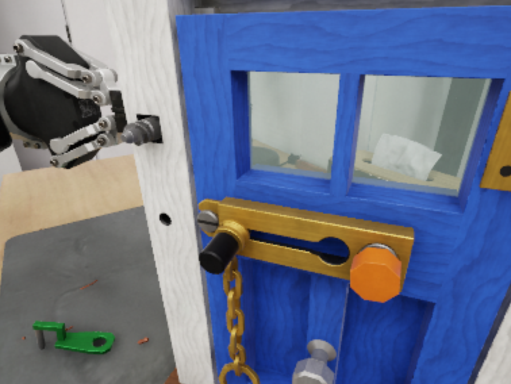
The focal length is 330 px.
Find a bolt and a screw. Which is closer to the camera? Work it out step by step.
Bolt: pixel (145, 126), depth ~ 17.0 cm
Screw: pixel (368, 271), depth ~ 13.5 cm
Comparison: 13.5 < 17.0
Closer: screw
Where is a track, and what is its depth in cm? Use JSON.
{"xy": [346, 229], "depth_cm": 15.0}
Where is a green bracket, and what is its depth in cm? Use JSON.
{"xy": [76, 340], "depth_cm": 33.0}
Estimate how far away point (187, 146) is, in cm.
17.6
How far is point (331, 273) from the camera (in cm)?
16.4
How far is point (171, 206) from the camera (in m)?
0.196
